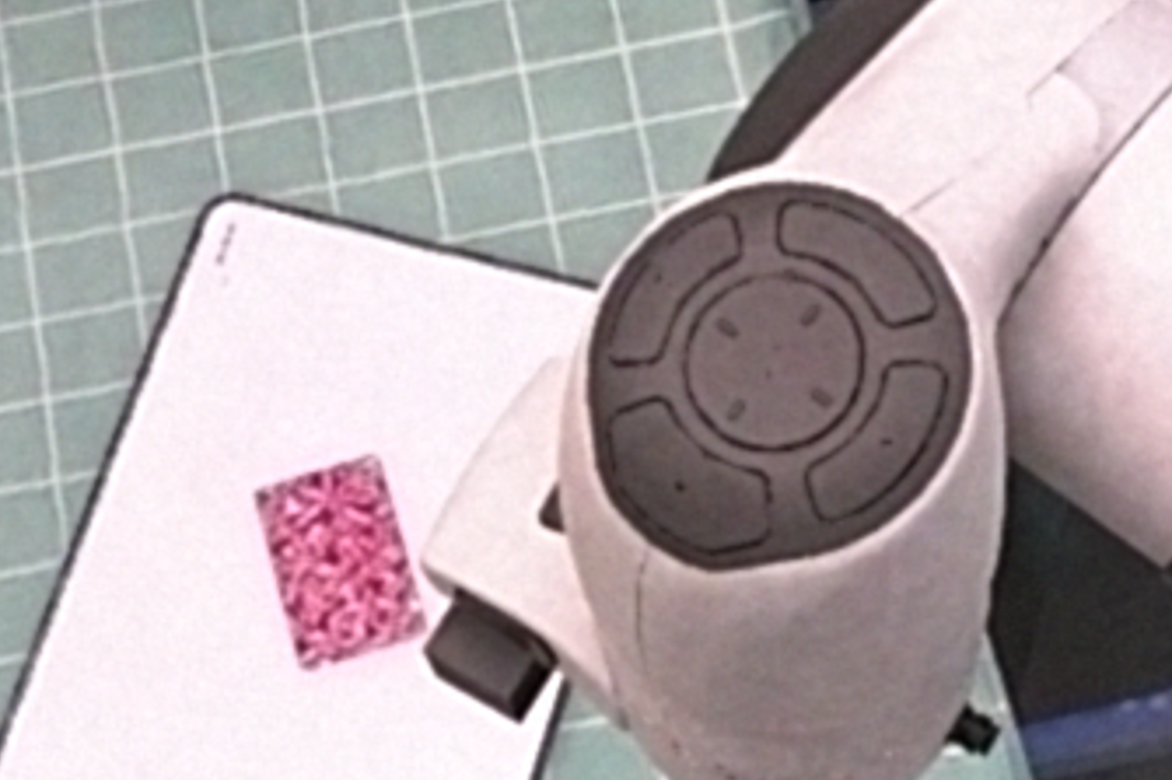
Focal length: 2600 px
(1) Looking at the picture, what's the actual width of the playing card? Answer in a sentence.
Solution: The playing card is roughly 2.2 in across.
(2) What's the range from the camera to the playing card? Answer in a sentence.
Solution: Measured from the camera, the playing card is 44.1 in away.
